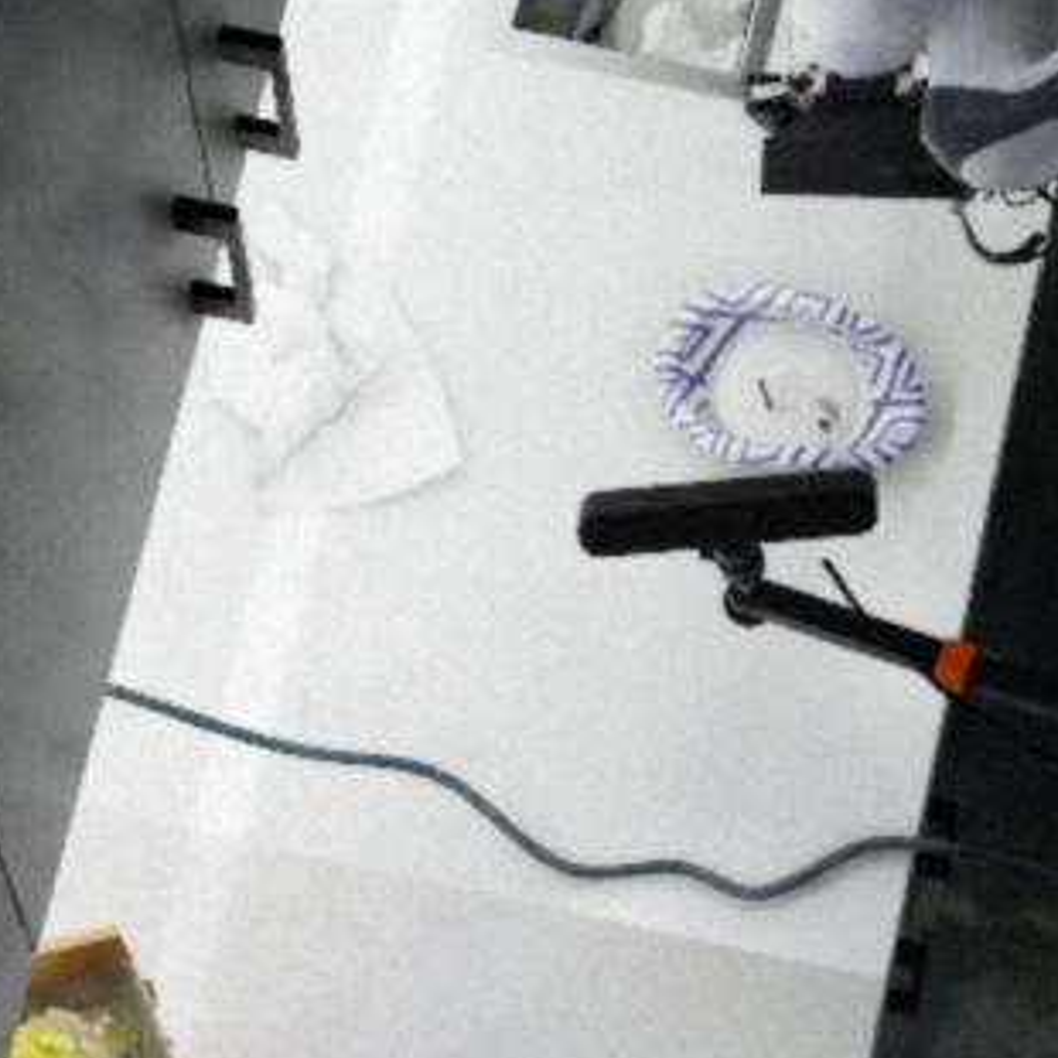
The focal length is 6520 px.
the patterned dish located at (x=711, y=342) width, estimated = 12cm
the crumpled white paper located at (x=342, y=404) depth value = 424cm
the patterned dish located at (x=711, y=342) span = 17cm
